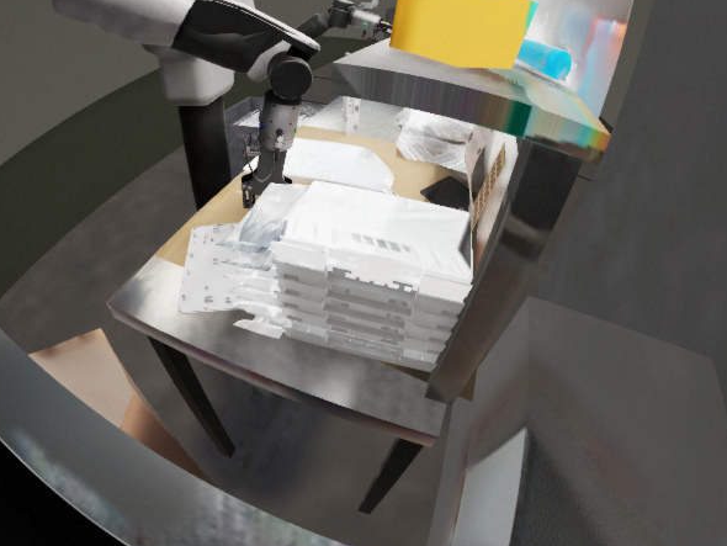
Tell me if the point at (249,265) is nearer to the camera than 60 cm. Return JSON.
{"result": true}

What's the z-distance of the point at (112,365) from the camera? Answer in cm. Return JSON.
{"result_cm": 65.7}

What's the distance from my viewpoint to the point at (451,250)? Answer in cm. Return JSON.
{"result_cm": 42.7}

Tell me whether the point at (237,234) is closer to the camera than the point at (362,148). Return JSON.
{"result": true}

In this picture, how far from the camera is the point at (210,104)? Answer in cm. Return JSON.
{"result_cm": 85.4}

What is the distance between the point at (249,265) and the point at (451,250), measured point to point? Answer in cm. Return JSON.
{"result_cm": 23.1}

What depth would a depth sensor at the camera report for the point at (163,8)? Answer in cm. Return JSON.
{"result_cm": 32.8}

